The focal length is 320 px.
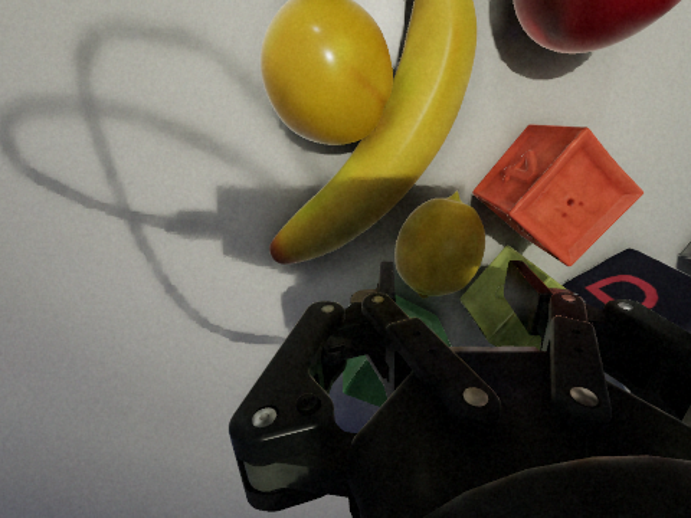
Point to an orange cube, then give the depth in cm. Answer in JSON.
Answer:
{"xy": [557, 206], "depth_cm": 15.1}

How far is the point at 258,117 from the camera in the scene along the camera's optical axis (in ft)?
0.606

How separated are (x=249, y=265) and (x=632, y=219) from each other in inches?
10.81

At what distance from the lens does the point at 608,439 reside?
63 mm

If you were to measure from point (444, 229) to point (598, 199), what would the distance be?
83 millimetres

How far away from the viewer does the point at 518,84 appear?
17.4 centimetres

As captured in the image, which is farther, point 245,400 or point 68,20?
point 68,20

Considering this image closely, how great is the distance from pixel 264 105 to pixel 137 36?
0.063 m

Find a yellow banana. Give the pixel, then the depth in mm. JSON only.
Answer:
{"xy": [448, 64], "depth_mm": 140}

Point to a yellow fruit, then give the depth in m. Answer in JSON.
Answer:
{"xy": [323, 48], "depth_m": 0.124}

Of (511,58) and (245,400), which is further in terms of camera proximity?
(511,58)

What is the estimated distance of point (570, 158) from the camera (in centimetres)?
14.2

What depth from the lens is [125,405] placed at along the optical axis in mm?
267

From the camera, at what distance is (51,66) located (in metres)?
0.178

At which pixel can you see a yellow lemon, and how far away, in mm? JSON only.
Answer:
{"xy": [451, 248], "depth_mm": 160}

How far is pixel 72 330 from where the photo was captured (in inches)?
9.43

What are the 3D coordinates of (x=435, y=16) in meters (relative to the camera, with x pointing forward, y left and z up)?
(0.136, -0.041, 0.107)

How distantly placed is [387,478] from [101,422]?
29.6 centimetres

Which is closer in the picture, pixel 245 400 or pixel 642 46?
pixel 245 400

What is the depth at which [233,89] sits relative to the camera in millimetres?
180

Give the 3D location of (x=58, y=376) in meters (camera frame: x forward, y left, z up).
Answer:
(0.255, 0.197, -0.082)
